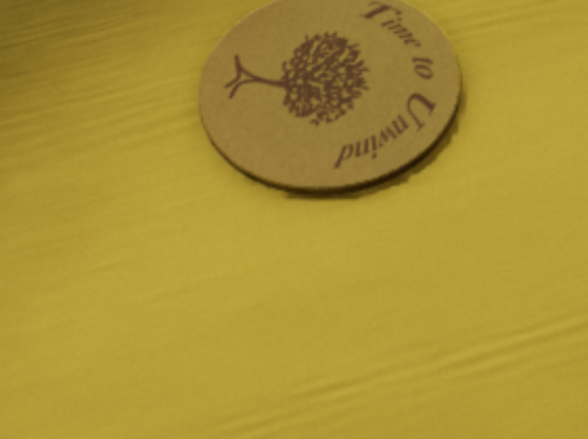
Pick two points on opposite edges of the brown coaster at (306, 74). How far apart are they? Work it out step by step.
Physical size ~ 9.7 cm
Edge pixels: (199, 90), (462, 90)
Apparent size = 462 - 199 = 263 px
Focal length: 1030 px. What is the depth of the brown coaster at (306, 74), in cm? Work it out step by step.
Distance from the camera = focal length * physical size / apparent size = 1030 * 9.7 / 263 = 38.0 cm
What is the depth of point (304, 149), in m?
0.363
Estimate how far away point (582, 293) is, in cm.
33.2
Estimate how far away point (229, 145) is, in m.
0.365
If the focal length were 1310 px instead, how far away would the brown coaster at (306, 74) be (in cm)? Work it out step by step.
Distance from the camera = focal length * physical size / apparent size = 1310 * 9.7 / 263 = 48.3 cm
